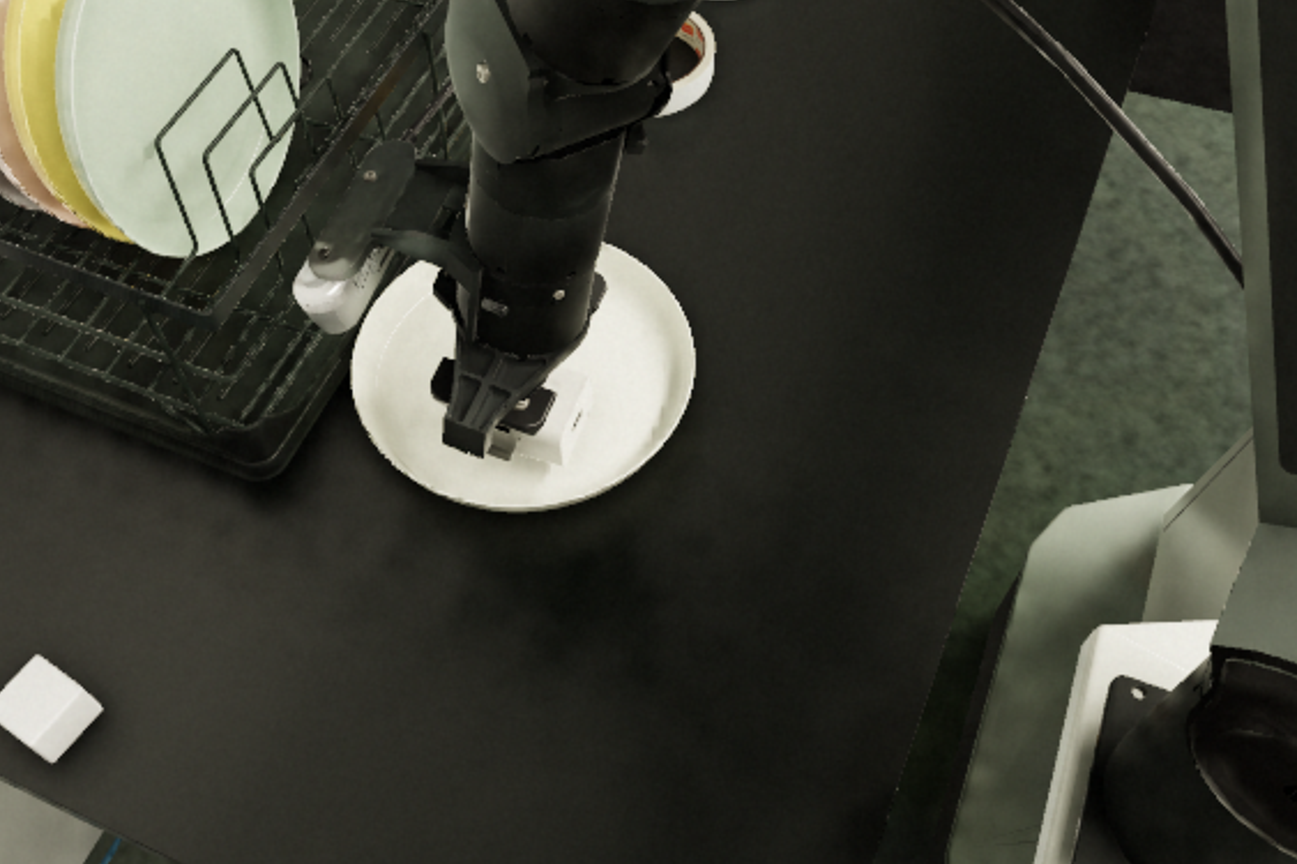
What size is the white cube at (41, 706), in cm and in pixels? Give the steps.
Physical span ≈ 4.0 cm
Edge pixels: (12, 679), (75, 738)
Span in pixels = √((75 − 12)² + (738 − 679)²) = 86 px
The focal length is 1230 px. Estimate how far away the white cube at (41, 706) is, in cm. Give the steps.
Depth = focal length × physical span / span in pixels = 1230 × 4.0 / 86 = 57.2 cm
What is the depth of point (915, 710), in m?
0.58
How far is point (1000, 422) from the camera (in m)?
0.66
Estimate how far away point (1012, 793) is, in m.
1.02
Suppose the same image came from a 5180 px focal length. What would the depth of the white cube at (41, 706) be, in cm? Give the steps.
Depth = focal length × physical span / span in pixels = 5180 × 4.0 / 86 = 240.9 cm
